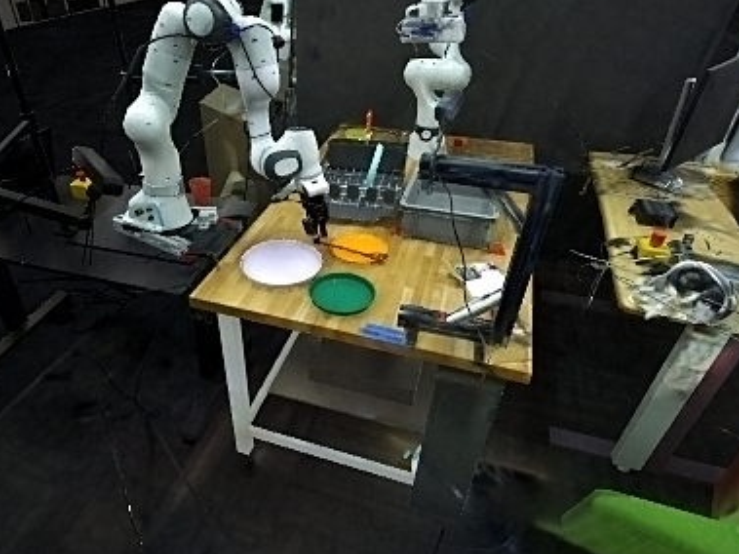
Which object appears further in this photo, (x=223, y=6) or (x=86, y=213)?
(x=223, y=6)

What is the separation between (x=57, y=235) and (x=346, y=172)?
3.496ft

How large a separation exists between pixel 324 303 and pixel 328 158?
83.9 centimetres

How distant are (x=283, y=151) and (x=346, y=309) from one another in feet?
1.532

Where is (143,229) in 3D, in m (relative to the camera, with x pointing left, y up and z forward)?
(0.708, 0.153, 1.502)

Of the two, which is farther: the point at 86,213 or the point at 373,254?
the point at 373,254

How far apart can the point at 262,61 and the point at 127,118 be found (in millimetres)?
384

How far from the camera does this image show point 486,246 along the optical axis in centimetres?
164.8

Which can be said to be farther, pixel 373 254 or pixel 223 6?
pixel 373 254

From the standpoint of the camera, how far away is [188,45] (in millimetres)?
1253

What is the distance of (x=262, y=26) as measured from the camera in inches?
47.70

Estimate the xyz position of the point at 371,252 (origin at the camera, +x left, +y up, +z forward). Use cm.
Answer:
(-0.5, 7.6, 158.6)

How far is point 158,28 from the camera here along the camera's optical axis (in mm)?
1219

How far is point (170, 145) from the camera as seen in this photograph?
4.543 feet

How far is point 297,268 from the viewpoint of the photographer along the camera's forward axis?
1.494 metres

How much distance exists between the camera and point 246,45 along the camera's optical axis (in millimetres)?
1221

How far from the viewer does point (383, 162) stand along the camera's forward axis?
1.959m
